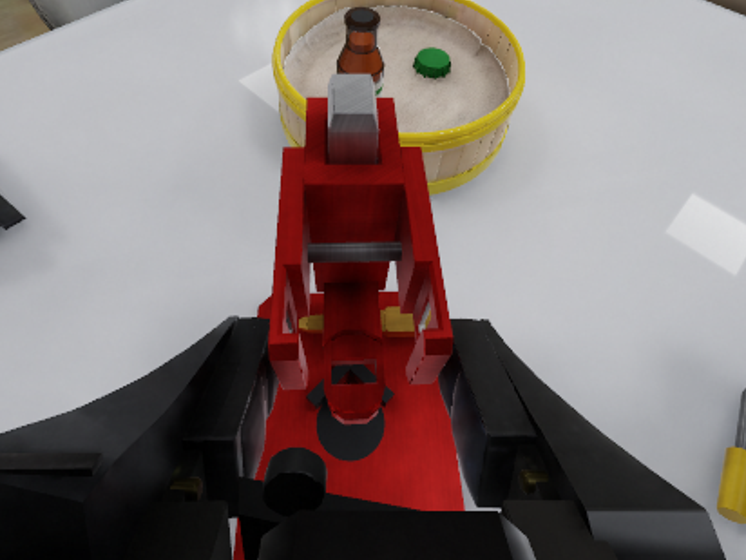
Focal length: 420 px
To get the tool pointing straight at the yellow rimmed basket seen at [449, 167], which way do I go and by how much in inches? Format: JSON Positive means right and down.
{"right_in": 3.0, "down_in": -0.5}

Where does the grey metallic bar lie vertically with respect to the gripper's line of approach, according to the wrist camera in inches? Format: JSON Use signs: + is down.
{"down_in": -2.4}

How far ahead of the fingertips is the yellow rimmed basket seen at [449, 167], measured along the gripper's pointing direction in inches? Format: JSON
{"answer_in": 8.9}

